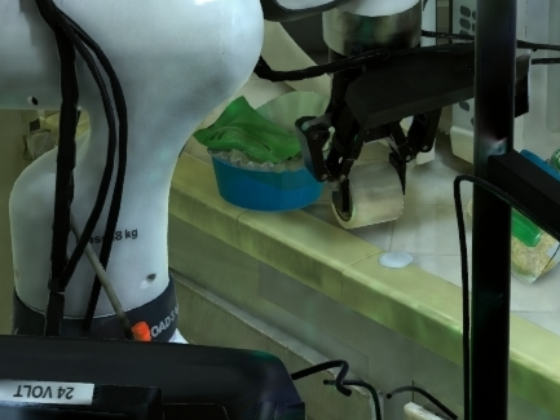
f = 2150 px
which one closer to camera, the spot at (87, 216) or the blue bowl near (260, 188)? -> the spot at (87, 216)
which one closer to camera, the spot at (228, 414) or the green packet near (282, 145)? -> the spot at (228, 414)
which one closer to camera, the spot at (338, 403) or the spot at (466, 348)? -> the spot at (466, 348)
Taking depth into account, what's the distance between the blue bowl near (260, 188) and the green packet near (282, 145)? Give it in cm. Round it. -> approximately 7 centimeters
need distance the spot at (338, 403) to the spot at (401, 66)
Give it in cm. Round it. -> approximately 34 centimeters
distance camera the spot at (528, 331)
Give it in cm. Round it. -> approximately 181 centimeters
